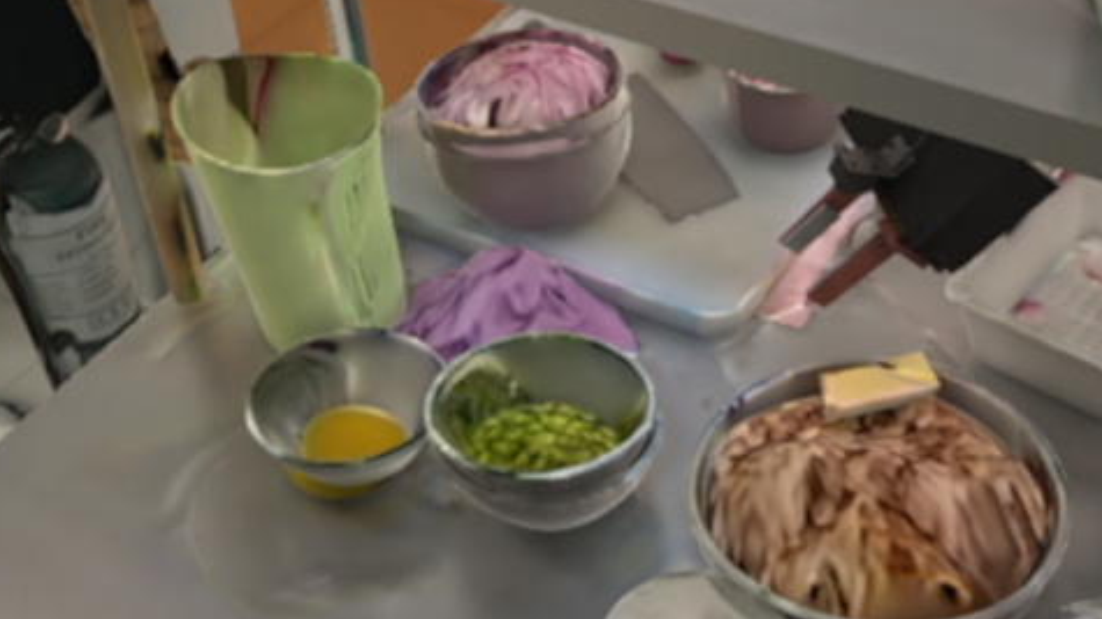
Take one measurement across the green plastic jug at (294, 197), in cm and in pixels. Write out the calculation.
Real size: about 13.6 cm
Edges: (211, 207), (385, 187)
Size in the image = sqrt((385 - 211)^2 + (207 - 187)^2) = 175 px
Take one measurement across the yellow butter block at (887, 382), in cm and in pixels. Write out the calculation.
Real size: about 7.8 cm
Edges: (823, 396), (934, 373)
Size in the image = sqrt((934 - 823)^2 + (396 - 373)^2) = 113 px
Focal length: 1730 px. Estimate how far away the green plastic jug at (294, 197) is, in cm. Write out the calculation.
Distance = focal length * real size / size in the image = 1730 * 13.6 / 175 = 134.4 cm
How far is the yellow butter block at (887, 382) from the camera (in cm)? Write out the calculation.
Distance = focal length * real size / size in the image = 1730 * 7.8 / 113 = 119.4 cm
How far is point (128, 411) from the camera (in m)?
1.38
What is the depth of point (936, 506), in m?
1.09
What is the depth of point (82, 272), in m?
2.37
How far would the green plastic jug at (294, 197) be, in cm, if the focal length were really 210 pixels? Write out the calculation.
Distance = focal length * real size / size in the image = 210 * 13.6 / 175 = 16.3 cm
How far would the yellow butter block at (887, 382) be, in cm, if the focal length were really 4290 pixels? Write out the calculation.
Distance = focal length * real size / size in the image = 4290 * 7.8 / 113 = 296.1 cm
